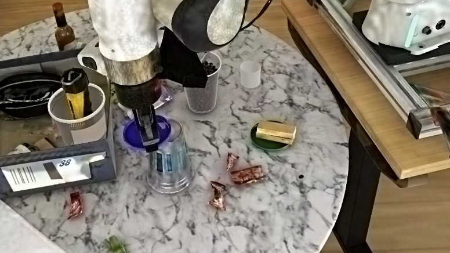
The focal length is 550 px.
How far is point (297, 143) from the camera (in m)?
1.15
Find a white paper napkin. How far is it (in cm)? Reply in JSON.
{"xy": [19, 249], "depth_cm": 102.1}
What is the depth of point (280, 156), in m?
1.12
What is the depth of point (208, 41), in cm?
72.5
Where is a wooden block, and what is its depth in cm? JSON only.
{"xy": [263, 126], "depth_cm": 114.7}
